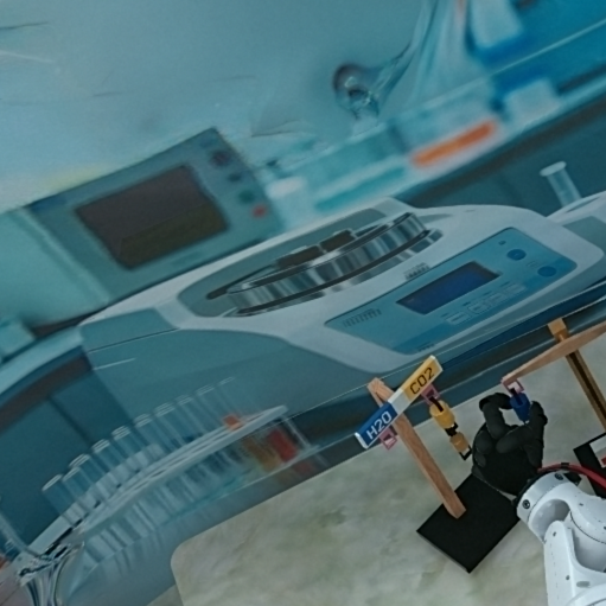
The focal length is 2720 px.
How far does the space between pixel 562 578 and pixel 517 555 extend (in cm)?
41.6

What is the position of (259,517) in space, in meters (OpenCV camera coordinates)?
(-0.066, 0.321, 4.068)

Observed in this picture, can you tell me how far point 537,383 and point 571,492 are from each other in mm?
528

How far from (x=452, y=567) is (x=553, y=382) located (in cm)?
32.8

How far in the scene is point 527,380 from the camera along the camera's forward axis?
13.207 feet

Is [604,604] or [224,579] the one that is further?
[224,579]

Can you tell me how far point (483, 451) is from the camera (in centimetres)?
357.1

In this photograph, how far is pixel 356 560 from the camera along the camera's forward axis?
3.954 m

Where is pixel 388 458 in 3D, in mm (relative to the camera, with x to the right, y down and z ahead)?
(127, 231, 4040)

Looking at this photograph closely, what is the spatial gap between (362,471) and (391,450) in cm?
5.4

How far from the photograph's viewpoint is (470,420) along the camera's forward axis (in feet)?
13.197

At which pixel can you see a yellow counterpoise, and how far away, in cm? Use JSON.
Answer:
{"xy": [439, 414], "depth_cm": 368.8}

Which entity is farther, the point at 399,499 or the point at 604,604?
the point at 399,499

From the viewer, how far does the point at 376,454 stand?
13.295 ft

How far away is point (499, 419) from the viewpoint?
3579 millimetres

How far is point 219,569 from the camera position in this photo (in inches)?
159.03

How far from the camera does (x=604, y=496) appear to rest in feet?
12.549
